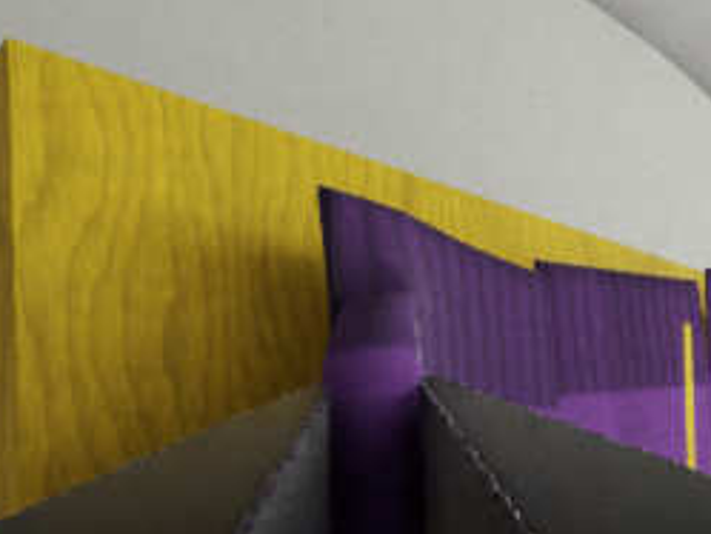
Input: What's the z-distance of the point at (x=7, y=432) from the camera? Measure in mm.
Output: It's roughly 117 millimeters from the lens.
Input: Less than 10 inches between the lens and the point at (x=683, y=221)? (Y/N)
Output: N
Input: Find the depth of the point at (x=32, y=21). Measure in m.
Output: Close to 0.270 meters.
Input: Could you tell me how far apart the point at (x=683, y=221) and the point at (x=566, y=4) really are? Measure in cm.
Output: Close to 17.5 centimeters.
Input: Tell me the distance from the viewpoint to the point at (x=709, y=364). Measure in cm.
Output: I'd estimate 23.4 centimeters.
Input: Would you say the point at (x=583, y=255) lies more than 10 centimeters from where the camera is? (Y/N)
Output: Y
